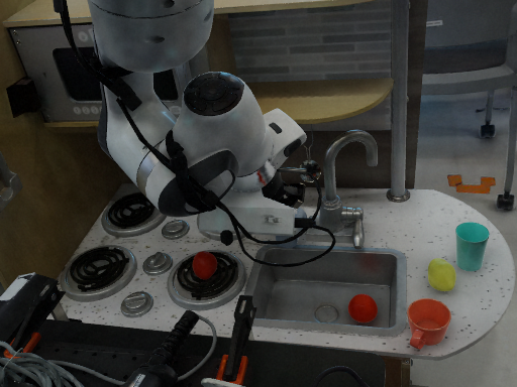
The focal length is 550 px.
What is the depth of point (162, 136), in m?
0.654
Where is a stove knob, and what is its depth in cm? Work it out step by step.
Position in the image: (136, 304)
Opposite edges: (125, 302), (147, 302)
Span in the image = 147 − 125 = 22 px
Real span ≈ 3.6 cm
Depth = focal length × real span / span in the image = 550 × 3.6 / 22 = 90.0 cm
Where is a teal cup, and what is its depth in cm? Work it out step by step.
Position in the image: (471, 250)
Opposite edges: (472, 221), (472, 271)
Span in the image = 271 − 221 = 50 px
Real span ≈ 7.7 cm
Depth = focal length × real span / span in the image = 550 × 7.7 / 50 = 84.7 cm
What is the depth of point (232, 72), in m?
0.937
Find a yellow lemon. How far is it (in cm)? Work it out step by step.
Position in the image: (447, 276)
Opposite edges: (442, 259), (442, 291)
Span in the image = 291 − 259 = 32 px
Real span ≈ 4.9 cm
Depth = focal length × real span / span in the image = 550 × 4.9 / 32 = 84.2 cm
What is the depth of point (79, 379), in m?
0.621
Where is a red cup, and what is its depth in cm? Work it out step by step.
Position in the image: (433, 323)
Opposite edges: (427, 298), (432, 345)
Span in the image = √((432 − 427)² + (345 − 298)²) = 47 px
Real span ≈ 6.5 cm
Depth = focal length × real span / span in the image = 550 × 6.5 / 47 = 76.1 cm
